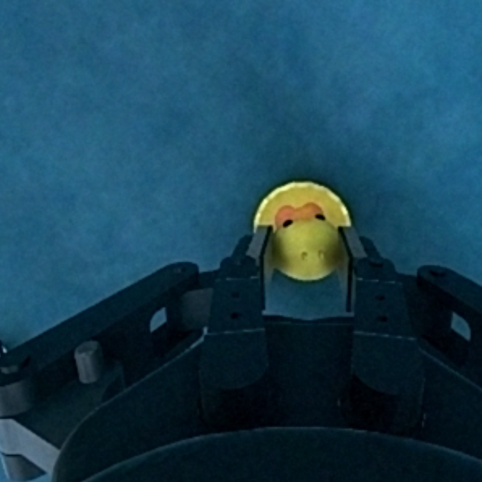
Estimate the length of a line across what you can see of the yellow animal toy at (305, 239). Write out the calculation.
Real span ≈ 3.3 cm
Edge pixels: (305, 204), (305, 279)
Span in pixels = 279 - 204 = 75 px
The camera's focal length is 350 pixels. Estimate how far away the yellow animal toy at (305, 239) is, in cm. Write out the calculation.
Distance = focal length · real span / span in pixels = 350 · 3.3 / 75 = 15.4 cm
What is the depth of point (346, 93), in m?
0.17
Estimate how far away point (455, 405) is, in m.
0.06
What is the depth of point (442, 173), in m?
0.18
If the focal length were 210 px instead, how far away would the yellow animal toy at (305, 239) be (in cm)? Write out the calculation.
Distance = focal length · real span / span in pixels = 210 · 3.3 / 75 = 9.2 cm
